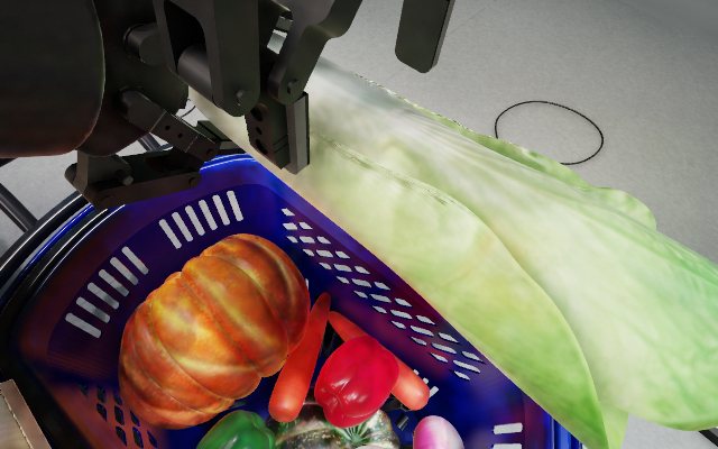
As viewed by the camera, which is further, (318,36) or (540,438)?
(540,438)

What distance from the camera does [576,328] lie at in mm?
143

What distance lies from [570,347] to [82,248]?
0.40m

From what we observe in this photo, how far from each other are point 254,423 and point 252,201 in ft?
0.81

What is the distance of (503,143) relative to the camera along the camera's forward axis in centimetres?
18.5

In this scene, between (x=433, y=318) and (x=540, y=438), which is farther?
(x=433, y=318)

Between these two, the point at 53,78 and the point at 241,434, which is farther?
the point at 241,434

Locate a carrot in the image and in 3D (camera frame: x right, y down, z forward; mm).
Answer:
[288,397], at (-74, 182, 415)

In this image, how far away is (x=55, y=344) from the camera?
0.35 metres

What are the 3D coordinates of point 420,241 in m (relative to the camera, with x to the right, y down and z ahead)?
(0.024, 0.007, 0.157)

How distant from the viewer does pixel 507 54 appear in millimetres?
1134

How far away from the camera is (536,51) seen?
1.15 metres

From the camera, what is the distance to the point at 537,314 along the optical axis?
0.459 ft

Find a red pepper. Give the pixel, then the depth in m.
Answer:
(364,386), 0.413 m

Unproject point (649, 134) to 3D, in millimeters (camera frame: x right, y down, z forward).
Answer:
(733, -228, 999)

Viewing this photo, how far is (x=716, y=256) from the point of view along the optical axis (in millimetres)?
819

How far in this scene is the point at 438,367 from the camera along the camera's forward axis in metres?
0.45

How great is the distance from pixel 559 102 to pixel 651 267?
105.4cm

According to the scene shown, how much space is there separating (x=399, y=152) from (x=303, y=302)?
12.35 inches

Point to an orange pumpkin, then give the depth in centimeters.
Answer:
(229, 335), 37.5 centimeters
